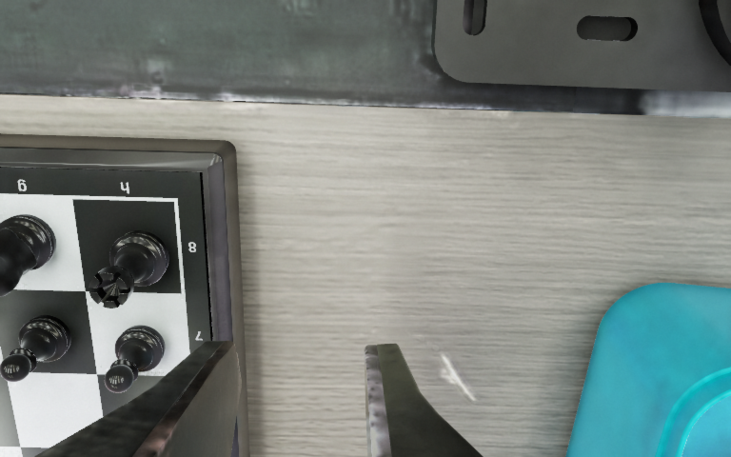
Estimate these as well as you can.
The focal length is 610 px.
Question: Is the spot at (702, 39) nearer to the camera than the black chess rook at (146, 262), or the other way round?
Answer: the spot at (702, 39)

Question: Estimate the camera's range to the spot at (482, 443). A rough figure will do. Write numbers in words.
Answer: twenty-four centimetres

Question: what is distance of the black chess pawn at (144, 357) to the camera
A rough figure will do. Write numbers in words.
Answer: twenty centimetres

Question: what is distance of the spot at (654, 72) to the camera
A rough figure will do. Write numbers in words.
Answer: sixteen centimetres

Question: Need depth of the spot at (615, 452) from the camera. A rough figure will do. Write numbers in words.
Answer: twenty centimetres

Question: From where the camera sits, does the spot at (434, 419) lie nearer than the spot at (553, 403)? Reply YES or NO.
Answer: YES

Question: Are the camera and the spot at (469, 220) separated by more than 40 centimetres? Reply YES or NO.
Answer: NO

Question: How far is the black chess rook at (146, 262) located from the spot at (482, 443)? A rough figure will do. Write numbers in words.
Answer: fifteen centimetres

